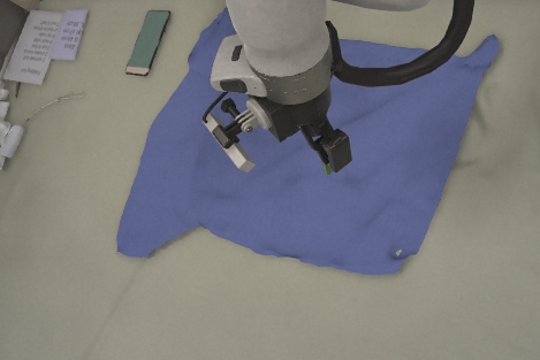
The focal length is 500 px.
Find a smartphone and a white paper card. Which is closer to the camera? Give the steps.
Smartphone: pixel (156, 31), depth ≈ 121.4 cm
White paper card: pixel (23, 66), depth ≈ 135.3 cm
Comparison: 121.4 < 135.3
Closer to the camera: smartphone
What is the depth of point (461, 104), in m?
0.880
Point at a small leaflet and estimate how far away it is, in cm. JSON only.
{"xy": [62, 43], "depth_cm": 133.1}
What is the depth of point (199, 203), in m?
1.016
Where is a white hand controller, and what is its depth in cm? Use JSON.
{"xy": [0, 158], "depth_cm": 126.1}
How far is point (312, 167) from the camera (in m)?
0.946
